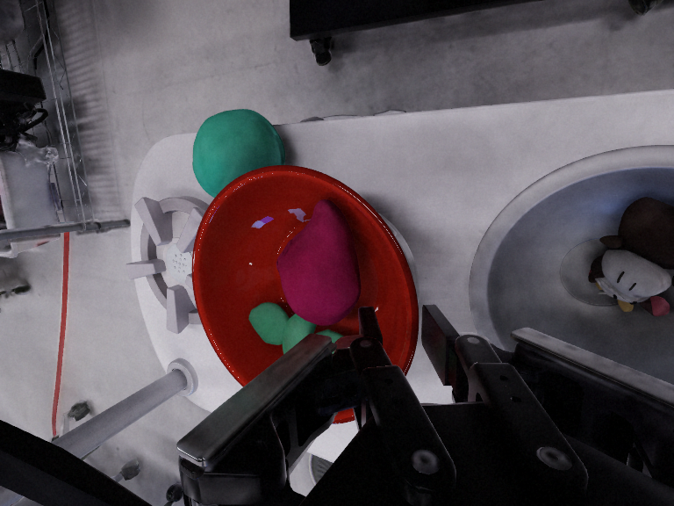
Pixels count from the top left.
1. How much should the hand move in the plane perpendicular to the gripper's axis to point right at the magenta plush toy at 321,243? (in inches)
left: 1.5 inches, up: 1.3 inches
2. How much should the hand move in the plane perpendicular to the gripper's axis to point right at the surface at 320,436? (in inches)
left: 1.7 inches, down: 6.5 inches
3. How much should the hand move in the plane perpendicular to the gripper's axis to point right at the surface at 663,141? (in inches)
right: 5.3 inches, up: 3.5 inches
4. How much should the hand move in the plane perpendicular to the gripper's axis to point right at the surface at 331,143? (in inches)
left: 1.3 inches, up: 3.8 inches
5. How far does the TCP still need to travel forward to reach the level of the magenta plush toy at 321,243? (in inches)
roughly 1.4 inches
6. How far must the end effector move forward until its tips are level with the surface at 663,141? (in inches)
roughly 0.7 inches
7. What advance is still needed to bring the fingertips level with the surface at 331,143? (in inches)
roughly 4.2 inches
